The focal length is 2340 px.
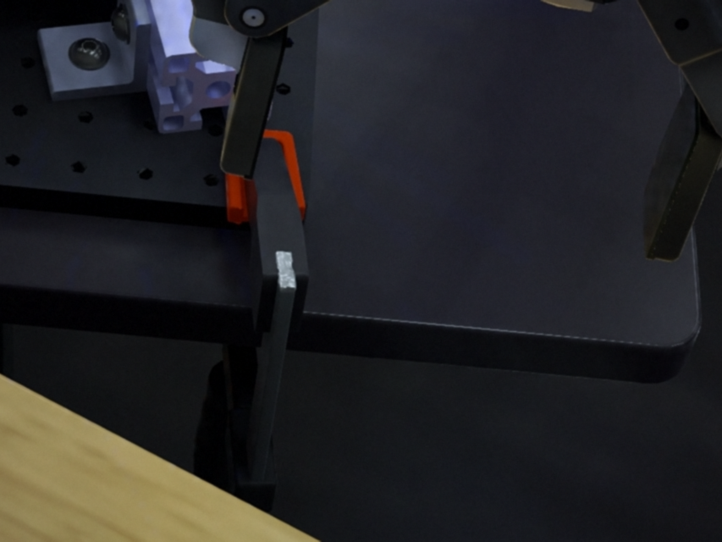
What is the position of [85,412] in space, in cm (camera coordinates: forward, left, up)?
(171.8, 20.2, -10.4)

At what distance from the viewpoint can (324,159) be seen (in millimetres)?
931

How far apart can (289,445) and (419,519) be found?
11.1 cm

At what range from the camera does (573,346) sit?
2.937 feet

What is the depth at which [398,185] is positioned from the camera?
36.52 inches

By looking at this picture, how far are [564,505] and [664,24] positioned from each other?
1292mm

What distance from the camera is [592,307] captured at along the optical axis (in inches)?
35.52

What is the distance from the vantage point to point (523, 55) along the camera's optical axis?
0.980 metres

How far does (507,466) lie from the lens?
1.737m

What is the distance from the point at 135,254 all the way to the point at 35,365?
865mm

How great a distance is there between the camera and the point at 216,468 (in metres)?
1.035

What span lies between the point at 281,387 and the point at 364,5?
2.610 feet

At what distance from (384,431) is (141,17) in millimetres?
881

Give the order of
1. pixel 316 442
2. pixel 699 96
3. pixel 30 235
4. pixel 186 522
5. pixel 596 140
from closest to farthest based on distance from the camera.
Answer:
pixel 699 96 < pixel 186 522 < pixel 30 235 < pixel 596 140 < pixel 316 442

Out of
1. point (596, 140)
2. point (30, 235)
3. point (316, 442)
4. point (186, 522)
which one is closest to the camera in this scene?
point (186, 522)

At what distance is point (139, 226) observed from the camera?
89.9cm

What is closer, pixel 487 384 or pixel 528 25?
pixel 528 25

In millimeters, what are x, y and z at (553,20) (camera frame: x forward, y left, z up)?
(994, -82, 106)

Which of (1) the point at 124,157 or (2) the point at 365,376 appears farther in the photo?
(2) the point at 365,376

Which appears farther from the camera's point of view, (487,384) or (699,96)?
(487,384)

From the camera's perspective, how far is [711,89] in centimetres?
46.6

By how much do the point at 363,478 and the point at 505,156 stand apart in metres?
0.797

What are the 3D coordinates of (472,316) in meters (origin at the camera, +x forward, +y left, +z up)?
(0.893, -0.043, -0.017)
